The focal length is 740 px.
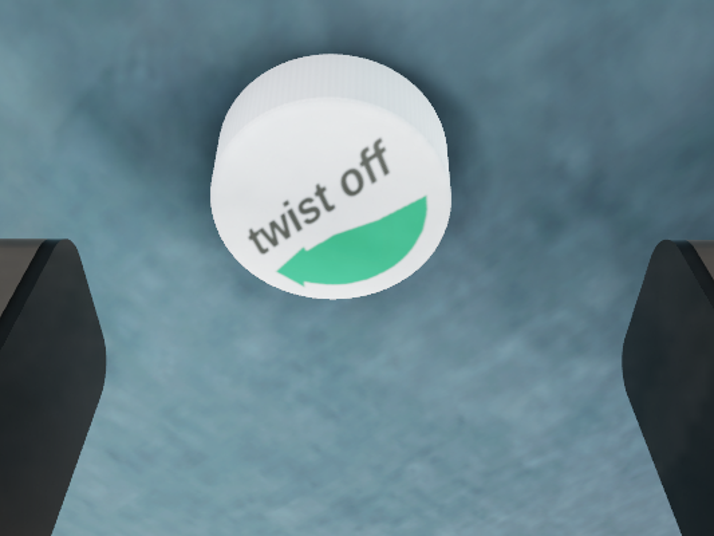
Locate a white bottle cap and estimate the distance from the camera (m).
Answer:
[343, 201], 0.097 m

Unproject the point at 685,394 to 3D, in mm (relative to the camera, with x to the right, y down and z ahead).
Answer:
(32, 12, 73)

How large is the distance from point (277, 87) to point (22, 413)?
0.160ft

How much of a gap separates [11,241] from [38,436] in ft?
0.065

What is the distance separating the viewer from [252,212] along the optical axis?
98mm

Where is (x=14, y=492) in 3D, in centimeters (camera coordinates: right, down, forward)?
(-3.0, 2.0, 6.6)

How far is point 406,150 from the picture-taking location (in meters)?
0.092

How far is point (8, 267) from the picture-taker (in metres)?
0.072

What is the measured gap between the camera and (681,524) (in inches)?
2.92

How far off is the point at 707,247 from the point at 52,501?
0.231 feet

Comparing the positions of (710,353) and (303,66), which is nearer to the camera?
(710,353)

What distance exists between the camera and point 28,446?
0.068m

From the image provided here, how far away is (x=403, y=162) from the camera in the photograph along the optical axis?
93mm

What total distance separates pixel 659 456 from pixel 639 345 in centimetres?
1.2

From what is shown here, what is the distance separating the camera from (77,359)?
0.263ft

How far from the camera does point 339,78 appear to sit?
9.2cm

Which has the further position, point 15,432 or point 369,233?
point 369,233
